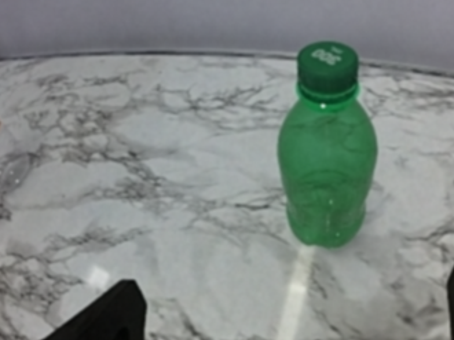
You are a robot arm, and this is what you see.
remaining fingertip advance to the green bottle cap at (339, 70) = 8.5 centimeters
shift to point the jaws at the green bottle cap at (339, 70) = right by 2.4 centimeters / up by 4.1 centimeters
end effector lateral offset to the green bottle at (330, 149) = right by 2.3 centimeters
